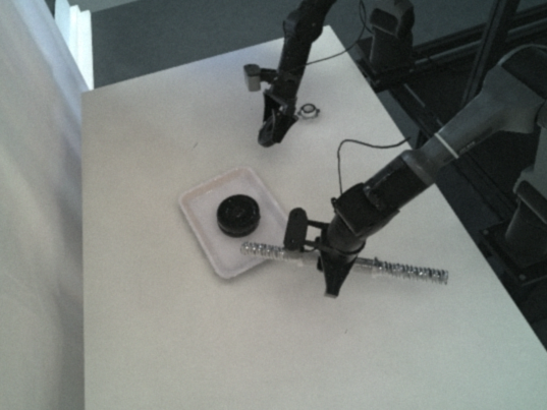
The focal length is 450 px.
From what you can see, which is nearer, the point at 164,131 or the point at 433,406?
the point at 433,406

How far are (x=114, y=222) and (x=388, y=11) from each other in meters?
0.81

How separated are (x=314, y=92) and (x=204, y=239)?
53.9 cm

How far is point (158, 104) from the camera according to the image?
1276 mm

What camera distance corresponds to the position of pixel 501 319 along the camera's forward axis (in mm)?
834

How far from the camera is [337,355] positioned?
2.673 feet

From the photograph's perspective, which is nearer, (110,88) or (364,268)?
(364,268)

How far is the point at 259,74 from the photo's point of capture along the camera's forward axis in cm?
91.8

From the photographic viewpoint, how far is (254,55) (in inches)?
53.91

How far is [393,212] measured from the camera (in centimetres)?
60.2

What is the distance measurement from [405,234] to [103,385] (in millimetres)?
662

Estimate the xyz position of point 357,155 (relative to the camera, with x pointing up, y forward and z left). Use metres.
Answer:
(0.118, 1.094, -0.195)

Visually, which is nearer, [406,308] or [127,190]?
[406,308]

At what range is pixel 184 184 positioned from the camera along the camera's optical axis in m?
1.08

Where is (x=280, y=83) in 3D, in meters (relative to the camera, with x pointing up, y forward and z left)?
(0.253, 0.950, -0.013)

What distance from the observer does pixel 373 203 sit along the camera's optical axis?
0.61 meters

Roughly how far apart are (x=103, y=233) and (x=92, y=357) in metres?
0.29
